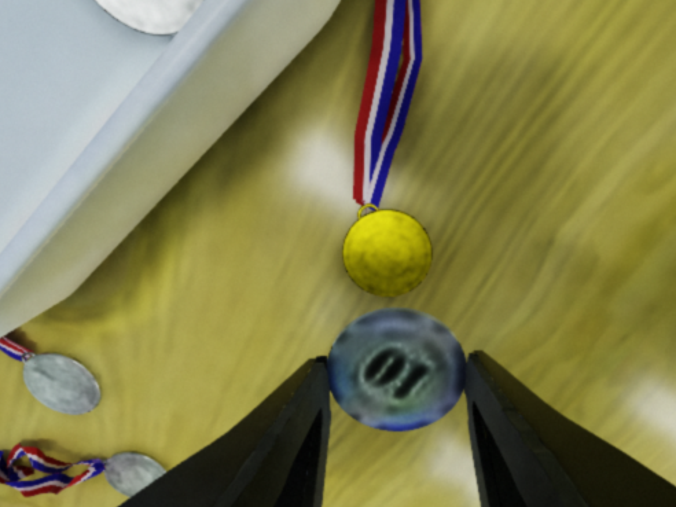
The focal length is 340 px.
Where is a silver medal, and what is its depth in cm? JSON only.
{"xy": [68, 377], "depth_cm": 16.3}
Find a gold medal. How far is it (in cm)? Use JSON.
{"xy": [386, 250], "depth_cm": 13.5}
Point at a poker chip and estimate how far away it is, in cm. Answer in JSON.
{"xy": [396, 381], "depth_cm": 9.6}
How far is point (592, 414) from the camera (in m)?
0.165
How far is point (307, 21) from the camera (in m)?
0.093
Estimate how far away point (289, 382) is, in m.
0.079
